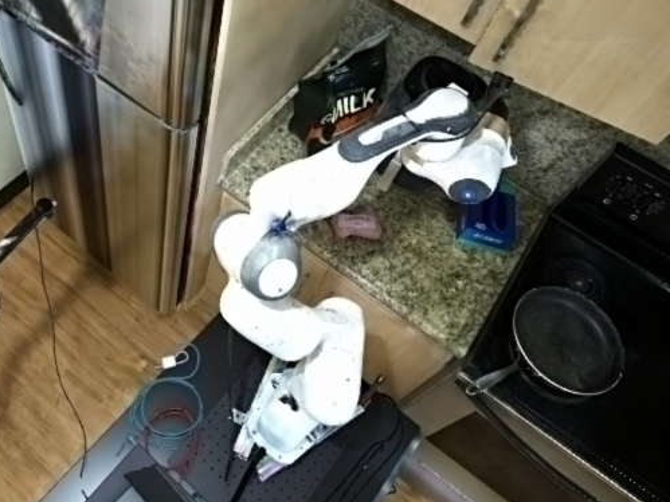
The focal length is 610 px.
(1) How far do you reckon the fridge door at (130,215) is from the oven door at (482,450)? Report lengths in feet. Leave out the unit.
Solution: 4.1
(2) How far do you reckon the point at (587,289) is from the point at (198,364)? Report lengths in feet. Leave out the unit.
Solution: 3.5
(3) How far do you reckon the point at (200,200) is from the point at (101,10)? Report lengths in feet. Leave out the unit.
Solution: 2.2
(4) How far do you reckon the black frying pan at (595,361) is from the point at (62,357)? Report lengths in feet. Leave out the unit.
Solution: 5.8
